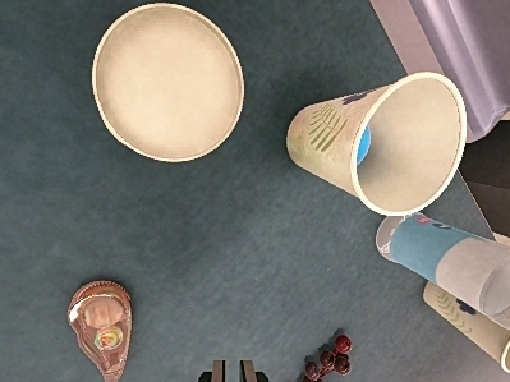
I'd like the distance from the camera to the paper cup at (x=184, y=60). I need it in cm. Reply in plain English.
Looking through the camera, the paper cup at (x=184, y=60) is about 9.0 centimetres away.
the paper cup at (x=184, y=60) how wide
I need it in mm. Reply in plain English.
The real width of the paper cup at (x=184, y=60) is roughly 55 millimetres.
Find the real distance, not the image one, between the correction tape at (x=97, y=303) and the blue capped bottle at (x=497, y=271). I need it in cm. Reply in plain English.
Between the correction tape at (x=97, y=303) and the blue capped bottle at (x=497, y=271), the distance is 27.8 centimetres.
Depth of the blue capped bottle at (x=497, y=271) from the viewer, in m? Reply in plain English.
In camera coordinates, the blue capped bottle at (x=497, y=271) has a depth of 0.167 metres.
